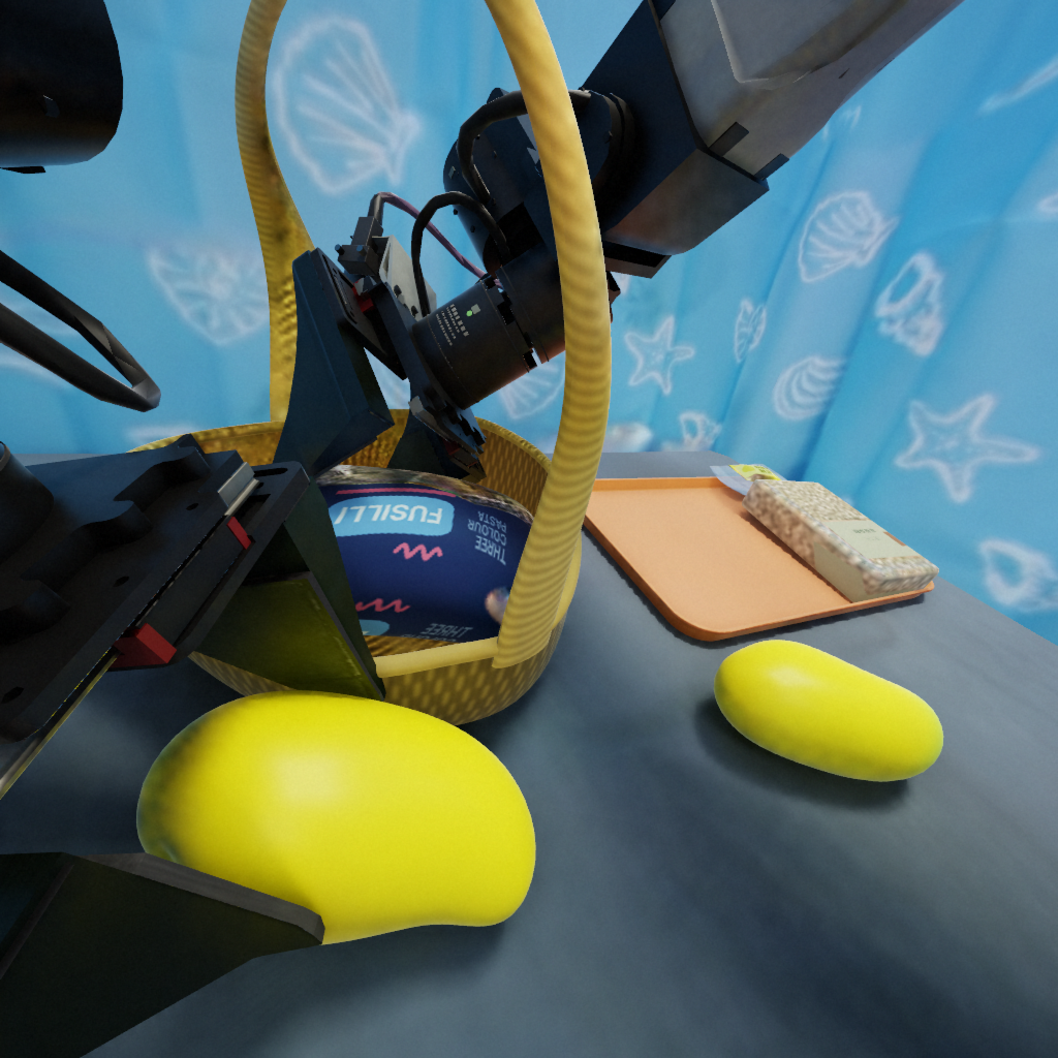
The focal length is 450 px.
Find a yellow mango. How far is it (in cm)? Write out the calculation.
Location: (827, 693)
Endpoints: (804, 765), (849, 664)
Size in pixels = sqrt((849 - 804)**2 + (765 - 664)**2) = 111 px
True size ~ 5.5 cm
Distance from the camera = focal length * true size / size in pixels = 450 * 5.5 / 111 = 22.3 cm
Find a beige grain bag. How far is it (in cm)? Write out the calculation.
Location: (789, 506)
Endpoints: (725, 464), (905, 591)
Size in pixels = sqrt((905 - 725)**2 + (591 - 464)**2) = 220 px
True size ~ 21.4 cm
Distance from the camera = focal length * true size / size in pixels = 450 * 21.4 / 220 = 43.8 cm
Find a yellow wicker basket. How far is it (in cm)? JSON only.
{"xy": [540, 588], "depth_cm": 16.0}
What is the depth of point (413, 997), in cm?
14.1
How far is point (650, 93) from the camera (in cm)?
16.6
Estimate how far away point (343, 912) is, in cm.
11.2
